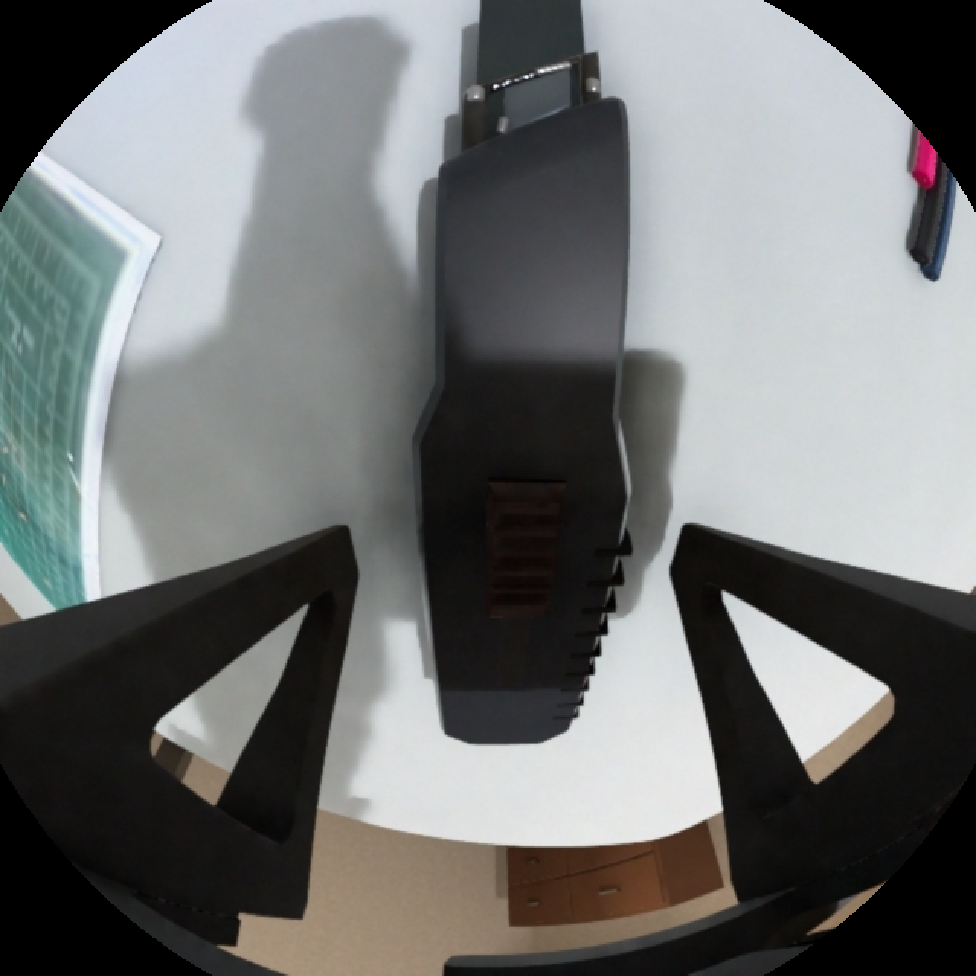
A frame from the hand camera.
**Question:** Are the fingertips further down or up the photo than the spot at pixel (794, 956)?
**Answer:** In the photo, the fingertips appear further up.

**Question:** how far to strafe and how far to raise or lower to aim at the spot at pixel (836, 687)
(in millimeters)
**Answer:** The alignment correction needed for the spot at pixel (836, 687) in the end effector's frame is 204 millimeters to the right and 124 millimeters down.

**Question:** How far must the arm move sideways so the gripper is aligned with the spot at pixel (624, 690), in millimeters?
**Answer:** The lateral move that lines the hand up with the spot at pixel (624, 690) is 41 millimeters to the right.

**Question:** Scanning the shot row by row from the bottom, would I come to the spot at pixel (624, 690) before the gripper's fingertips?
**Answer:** Yes.

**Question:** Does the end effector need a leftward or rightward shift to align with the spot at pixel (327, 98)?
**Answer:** Measured against the claw, the spot at pixel (327, 98) lies left.

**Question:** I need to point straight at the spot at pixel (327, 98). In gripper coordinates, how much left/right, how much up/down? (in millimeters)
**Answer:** To center the spot at pixel (327, 98) on the tool axis, the gripper moves 39 millimeters to the left and 97 millimeters up.

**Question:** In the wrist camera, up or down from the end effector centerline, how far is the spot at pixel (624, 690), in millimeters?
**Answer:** Seen from the wrist camera, the spot at pixel (624, 690) sits off the gripper axis vertically, at 69 millimeters down.

